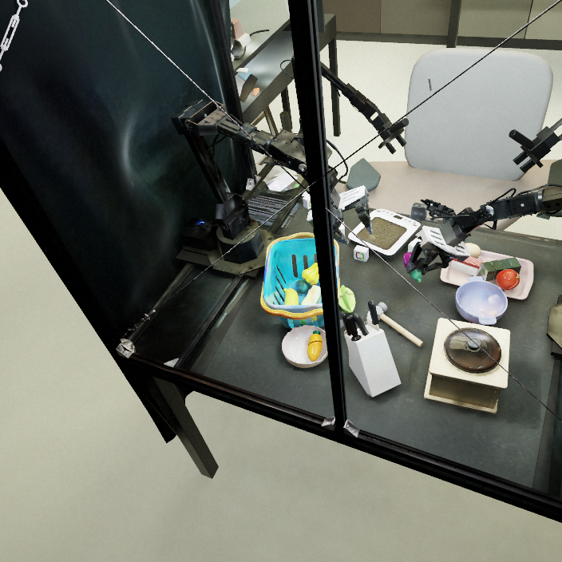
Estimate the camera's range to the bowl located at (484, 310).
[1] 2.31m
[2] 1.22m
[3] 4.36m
2
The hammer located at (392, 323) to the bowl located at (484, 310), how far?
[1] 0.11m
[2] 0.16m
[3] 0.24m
3
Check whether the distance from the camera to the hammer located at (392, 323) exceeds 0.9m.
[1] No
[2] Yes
2
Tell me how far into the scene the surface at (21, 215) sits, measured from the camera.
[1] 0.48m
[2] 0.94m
2
